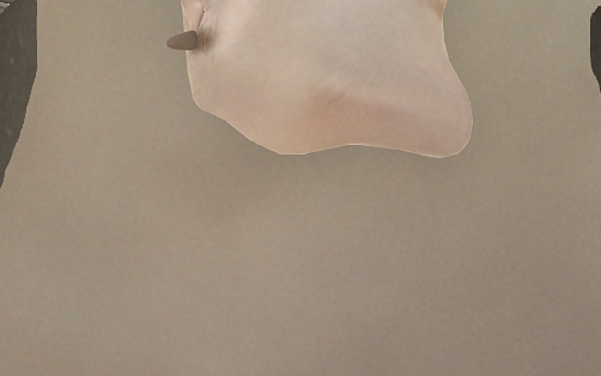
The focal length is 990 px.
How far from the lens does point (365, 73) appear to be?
0.15m

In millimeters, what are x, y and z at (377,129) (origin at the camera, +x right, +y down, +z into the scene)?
(11, -9, 147)

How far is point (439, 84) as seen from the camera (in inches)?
5.54

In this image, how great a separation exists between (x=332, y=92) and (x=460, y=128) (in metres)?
0.02

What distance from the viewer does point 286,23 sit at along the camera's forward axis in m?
0.15

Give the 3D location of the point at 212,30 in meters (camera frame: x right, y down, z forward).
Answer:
(-0.013, -0.023, 0.146)

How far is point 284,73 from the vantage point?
14.8cm

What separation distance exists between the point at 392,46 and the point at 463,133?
1.7 centimetres

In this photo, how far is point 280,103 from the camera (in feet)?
0.49

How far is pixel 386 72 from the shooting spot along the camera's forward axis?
0.15m

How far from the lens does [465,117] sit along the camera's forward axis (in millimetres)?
139

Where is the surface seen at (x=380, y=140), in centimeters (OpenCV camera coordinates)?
(1.2, -0.7, 14.8)

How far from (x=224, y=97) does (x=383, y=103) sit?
0.93 inches

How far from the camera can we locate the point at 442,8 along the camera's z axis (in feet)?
0.52

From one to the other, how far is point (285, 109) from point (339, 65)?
0.01 metres

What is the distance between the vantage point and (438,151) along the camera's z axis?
146 millimetres
